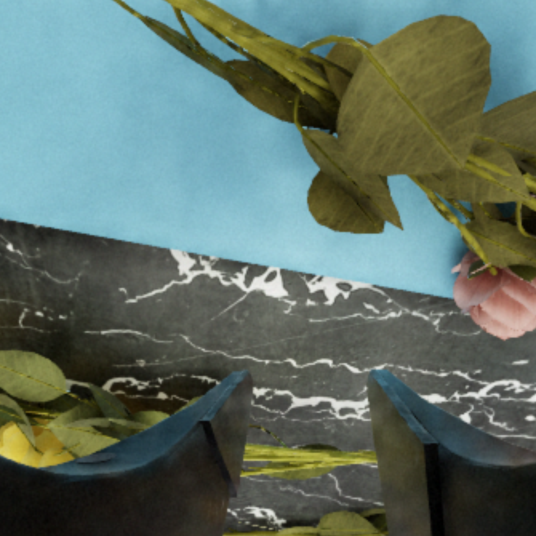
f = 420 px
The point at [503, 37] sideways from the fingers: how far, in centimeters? right by 7.7 cm
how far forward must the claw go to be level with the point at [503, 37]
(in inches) 4.6 in
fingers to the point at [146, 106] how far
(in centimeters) 13.7 cm
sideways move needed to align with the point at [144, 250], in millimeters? left by 92 mm
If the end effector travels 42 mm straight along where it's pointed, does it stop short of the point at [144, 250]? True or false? true
